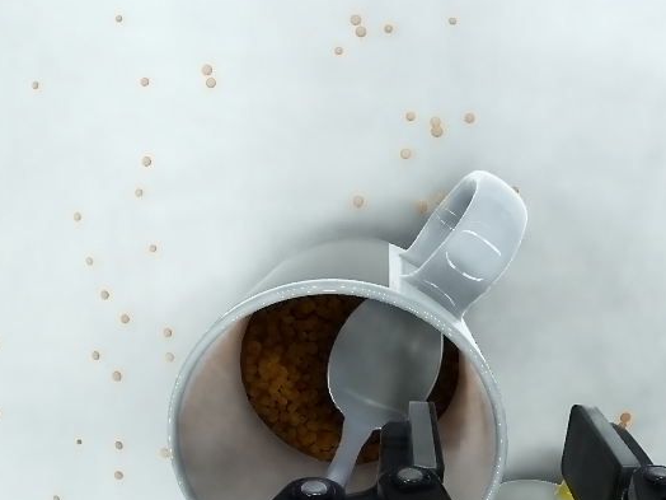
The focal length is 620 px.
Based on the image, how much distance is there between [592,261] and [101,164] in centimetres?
20.8

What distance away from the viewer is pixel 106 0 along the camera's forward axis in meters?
0.238

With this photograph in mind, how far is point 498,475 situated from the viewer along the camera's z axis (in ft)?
0.480

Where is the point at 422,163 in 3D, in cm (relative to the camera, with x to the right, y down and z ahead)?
(3.5, -3.4, 23.7)

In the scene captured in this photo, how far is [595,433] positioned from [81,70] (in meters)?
0.234

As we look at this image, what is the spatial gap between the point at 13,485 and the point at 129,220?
0.516 ft

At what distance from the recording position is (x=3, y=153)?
0.823 ft

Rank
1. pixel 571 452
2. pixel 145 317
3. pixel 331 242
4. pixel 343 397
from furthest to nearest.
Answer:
pixel 145 317 > pixel 331 242 > pixel 343 397 > pixel 571 452

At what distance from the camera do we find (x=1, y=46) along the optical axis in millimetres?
244

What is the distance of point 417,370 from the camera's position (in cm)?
20.1

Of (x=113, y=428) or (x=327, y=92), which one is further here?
(x=113, y=428)

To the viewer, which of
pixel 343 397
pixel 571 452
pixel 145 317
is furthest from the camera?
pixel 145 317

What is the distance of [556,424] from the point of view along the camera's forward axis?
0.248 m

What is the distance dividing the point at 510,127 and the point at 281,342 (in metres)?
0.120

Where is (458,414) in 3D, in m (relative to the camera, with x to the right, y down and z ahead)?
(0.042, 0.056, 0.202)

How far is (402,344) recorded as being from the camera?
205mm

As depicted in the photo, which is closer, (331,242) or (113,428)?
(331,242)

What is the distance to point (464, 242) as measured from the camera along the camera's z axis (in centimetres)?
15.2

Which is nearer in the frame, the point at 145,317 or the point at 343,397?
the point at 343,397

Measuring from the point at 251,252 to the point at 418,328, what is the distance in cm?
7.9

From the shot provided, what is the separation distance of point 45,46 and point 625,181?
0.829 feet

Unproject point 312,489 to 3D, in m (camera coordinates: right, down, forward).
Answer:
(-0.004, 0.044, 0.108)

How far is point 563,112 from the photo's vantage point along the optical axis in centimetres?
22.9
